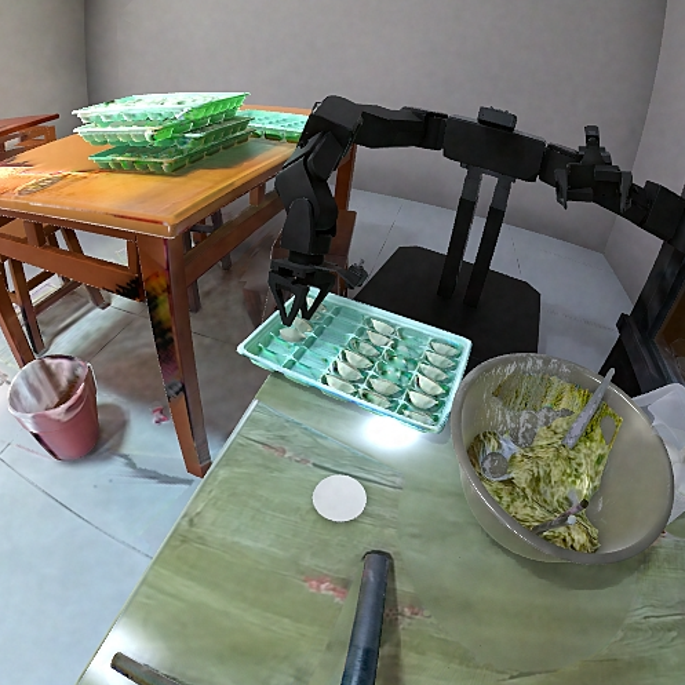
1. Camera distance of the spot at 557,538? (in metres) Number only.
0.379
2. Does the spot at 279,363 lie farther from the camera than the spot at 429,123? True or false?
False
3. Depth-wise, how much farther is the spot at 412,265 than the spot at 644,531? (in metres) Number only.
1.172
4. How far off is the spot at 582,542 from the spot at 279,363? (in metres) Number only.
0.507
5. I want to know how far the spot at 492,239 is from the camera. (in metres) Number only.
1.163
6. Quick one: depth of the spot at 582,542? (in metres) Number only.
0.381
